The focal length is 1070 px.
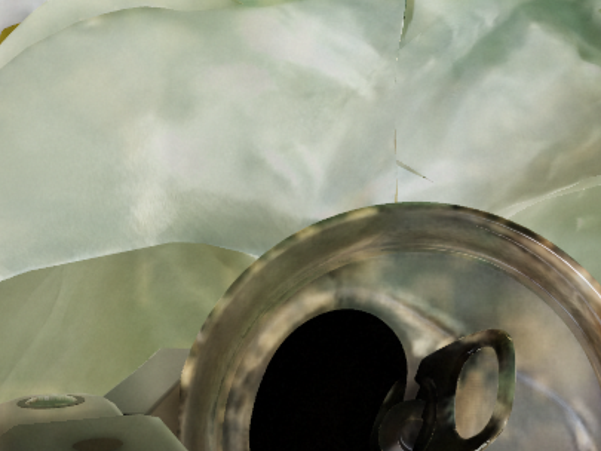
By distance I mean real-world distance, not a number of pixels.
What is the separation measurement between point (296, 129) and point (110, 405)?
14.2 cm

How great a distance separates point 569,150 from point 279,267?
131mm

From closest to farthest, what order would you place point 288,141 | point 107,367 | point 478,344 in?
point 478,344
point 288,141
point 107,367

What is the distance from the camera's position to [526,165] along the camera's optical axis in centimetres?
24.0

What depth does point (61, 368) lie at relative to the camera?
12.99 inches

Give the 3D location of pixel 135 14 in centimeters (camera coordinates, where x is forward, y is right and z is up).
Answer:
(24.1, -3.7, 4.7)

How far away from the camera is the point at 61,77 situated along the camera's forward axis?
23.8 cm

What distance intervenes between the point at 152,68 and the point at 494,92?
7.6 cm

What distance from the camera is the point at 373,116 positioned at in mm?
234

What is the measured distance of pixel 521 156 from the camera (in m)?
0.238

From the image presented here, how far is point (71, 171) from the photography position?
0.232 meters

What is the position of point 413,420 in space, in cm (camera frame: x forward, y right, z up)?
(11.9, 1.3, -2.2)

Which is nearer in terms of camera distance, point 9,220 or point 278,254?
point 278,254

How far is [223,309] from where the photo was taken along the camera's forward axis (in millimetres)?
123

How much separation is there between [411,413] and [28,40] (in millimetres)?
158

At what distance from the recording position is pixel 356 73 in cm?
23.2

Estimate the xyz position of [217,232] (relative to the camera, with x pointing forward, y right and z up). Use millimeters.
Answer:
(229, -18, -1)

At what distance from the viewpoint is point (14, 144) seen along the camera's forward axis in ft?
0.776

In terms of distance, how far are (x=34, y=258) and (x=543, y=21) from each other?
0.400 feet

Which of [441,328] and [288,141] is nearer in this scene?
[441,328]

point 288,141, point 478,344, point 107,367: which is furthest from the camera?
point 107,367

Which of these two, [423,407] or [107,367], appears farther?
[107,367]

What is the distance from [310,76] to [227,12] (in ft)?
0.081
